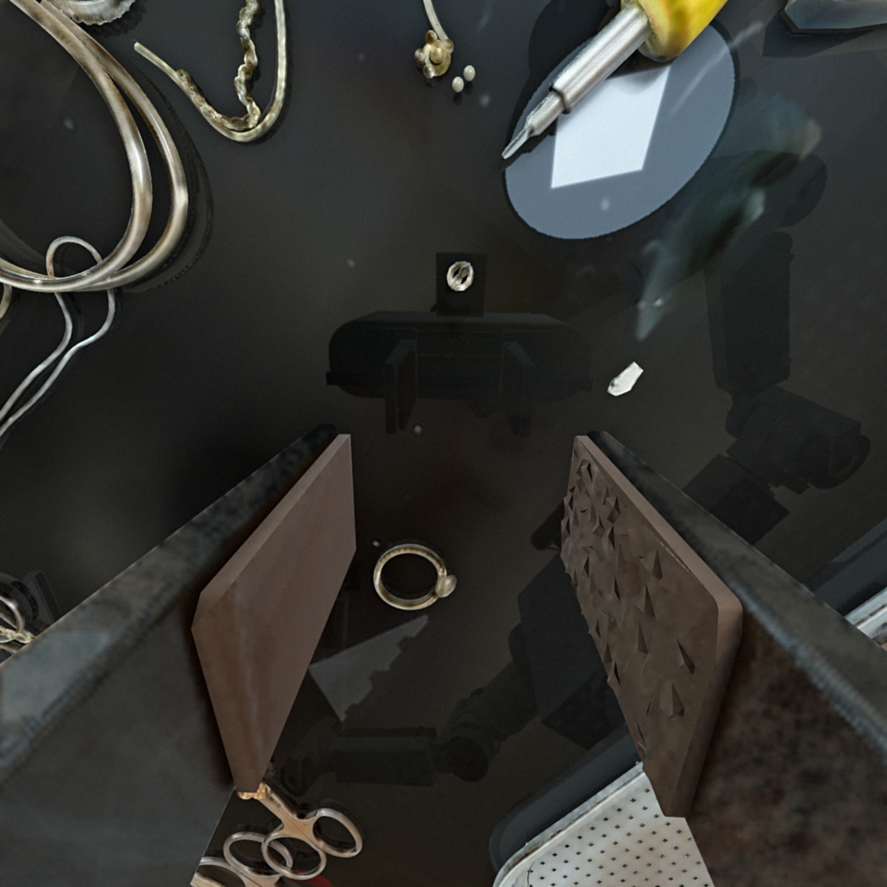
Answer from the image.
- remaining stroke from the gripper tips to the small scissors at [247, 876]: 4 cm
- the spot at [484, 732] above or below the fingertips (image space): below
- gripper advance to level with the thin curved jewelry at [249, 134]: 4 cm
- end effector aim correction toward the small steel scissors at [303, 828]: left 6 cm, down 16 cm
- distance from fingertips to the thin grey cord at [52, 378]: 12 cm
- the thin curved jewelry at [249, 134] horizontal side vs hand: left
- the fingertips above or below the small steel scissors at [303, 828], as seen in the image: above
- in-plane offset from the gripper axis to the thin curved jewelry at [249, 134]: left 5 cm, up 7 cm
